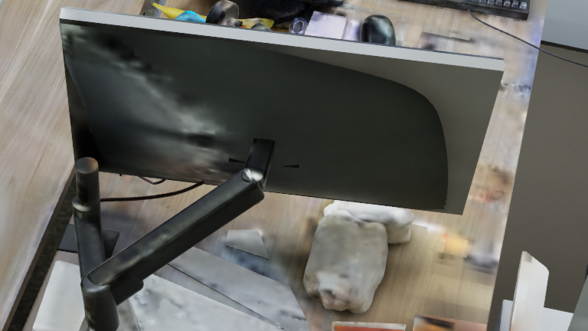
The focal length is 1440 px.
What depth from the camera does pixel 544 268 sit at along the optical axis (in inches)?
94.07

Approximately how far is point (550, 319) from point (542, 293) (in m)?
0.146

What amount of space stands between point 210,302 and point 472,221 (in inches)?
19.67

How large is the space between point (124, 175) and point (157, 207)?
94 mm

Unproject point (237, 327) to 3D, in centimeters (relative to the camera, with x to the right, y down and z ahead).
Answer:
(-8.9, 25.7, 228.8)

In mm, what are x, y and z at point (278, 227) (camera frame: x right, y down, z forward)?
(-27, 105, 2469)

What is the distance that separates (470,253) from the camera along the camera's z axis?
96.89 inches

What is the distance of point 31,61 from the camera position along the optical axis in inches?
104.00

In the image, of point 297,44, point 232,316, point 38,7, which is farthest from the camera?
point 38,7

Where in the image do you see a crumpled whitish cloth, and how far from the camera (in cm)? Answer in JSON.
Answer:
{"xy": [360, 260], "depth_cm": 237.1}

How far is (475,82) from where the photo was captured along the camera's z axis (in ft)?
6.924

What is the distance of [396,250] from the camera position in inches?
96.63

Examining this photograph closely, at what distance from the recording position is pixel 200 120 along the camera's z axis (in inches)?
86.21

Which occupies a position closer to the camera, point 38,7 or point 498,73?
point 498,73

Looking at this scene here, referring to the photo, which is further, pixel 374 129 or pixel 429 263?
pixel 429 263

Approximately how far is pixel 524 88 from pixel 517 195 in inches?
38.41

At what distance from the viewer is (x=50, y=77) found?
8.586 ft

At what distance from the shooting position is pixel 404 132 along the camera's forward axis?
220.6 cm
